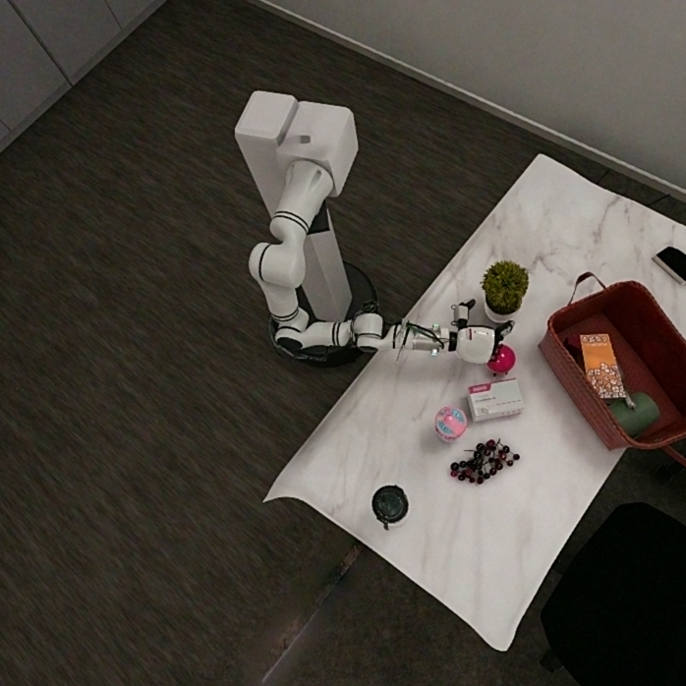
the red storage basket at column 632, row 318 z-depth (m)	1.3
lens-to-potted plant at column 504, row 308 distance (m)	1.4
distance camera to the spot at column 665, row 10 (m)	1.8
the spot at column 617, row 431 depth (m)	1.2
the potted plant at column 504, row 308–the red storage basket at column 632, row 318 distance (m)	0.3
the spot at column 303, row 525 camera depth (m)	2.0
farthest of the spot at column 311, row 411 and the spot at column 600, row 626	spot at column 311, row 411
the spot at column 159, row 404 depth estimate (m)	2.3
